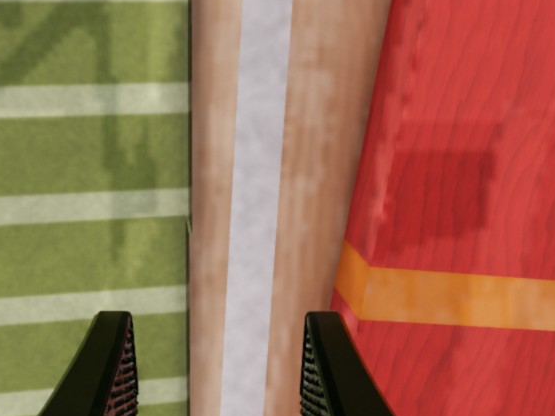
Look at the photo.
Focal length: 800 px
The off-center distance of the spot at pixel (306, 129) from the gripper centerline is 2.1 cm right.
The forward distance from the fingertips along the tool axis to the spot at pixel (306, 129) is 7.1 cm.
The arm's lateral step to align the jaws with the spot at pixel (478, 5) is 5.8 cm right.
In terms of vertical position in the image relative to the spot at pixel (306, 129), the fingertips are further down.
